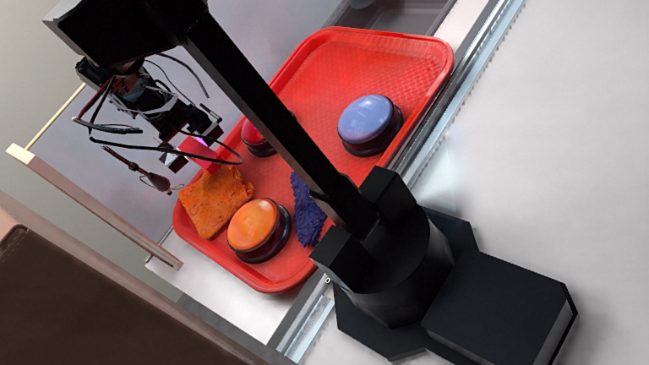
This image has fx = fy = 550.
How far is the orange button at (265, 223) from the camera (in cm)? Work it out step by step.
True size ≈ 8.1 cm
Opposite edges: (235, 254), (283, 206)
Size in the image = sqrt((283 - 235)^2 + (254 - 206)^2) = 68 px
Depth = focal length * true size / size in the image = 550 * 8.1 / 68 = 65.5 cm
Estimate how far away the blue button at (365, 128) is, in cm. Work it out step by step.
True size ≈ 8.0 cm
Opposite edges: (345, 149), (392, 102)
Size in the image = sqrt((392 - 345)^2 + (149 - 102)^2) = 66 px
Depth = focal length * true size / size in the image = 550 * 8.0 / 66 = 66.7 cm
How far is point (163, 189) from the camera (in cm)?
55.2
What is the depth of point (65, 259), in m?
0.38
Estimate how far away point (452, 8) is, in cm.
76.6
